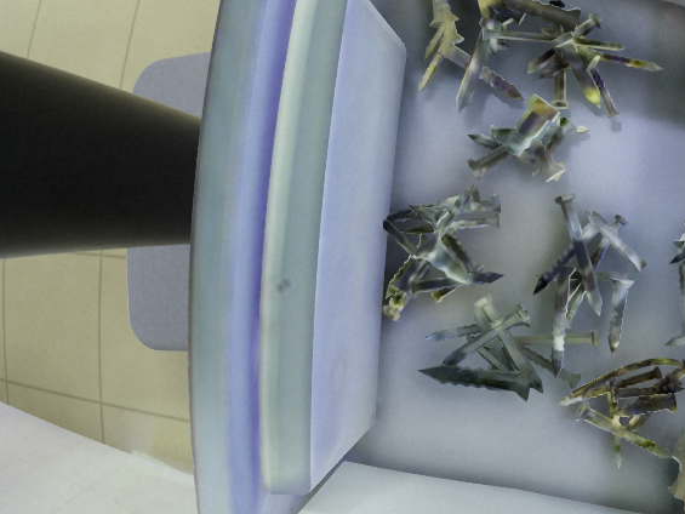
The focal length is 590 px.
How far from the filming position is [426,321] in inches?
6.63

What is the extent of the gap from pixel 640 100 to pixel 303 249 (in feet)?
0.342

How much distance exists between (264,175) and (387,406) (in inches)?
3.24

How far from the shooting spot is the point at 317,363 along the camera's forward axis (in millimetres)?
130

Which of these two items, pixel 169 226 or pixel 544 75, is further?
pixel 169 226

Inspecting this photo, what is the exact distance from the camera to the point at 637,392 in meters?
0.149

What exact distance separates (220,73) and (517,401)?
0.119 m

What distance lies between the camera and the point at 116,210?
0.411m

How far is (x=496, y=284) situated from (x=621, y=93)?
6.6 centimetres

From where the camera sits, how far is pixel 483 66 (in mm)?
156

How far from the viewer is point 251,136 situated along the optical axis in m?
0.120

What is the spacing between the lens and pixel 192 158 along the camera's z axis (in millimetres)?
494

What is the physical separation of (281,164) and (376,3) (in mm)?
66

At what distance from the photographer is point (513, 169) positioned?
6.33 inches

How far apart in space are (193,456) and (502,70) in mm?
129

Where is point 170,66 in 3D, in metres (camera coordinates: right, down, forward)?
(-0.292, -0.312, 0.926)

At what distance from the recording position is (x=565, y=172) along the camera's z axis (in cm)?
15.7

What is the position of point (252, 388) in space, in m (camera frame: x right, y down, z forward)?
(-0.020, 0.028, 0.129)

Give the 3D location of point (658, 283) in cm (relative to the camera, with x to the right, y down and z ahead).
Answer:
(9.0, 0.6, 15.2)
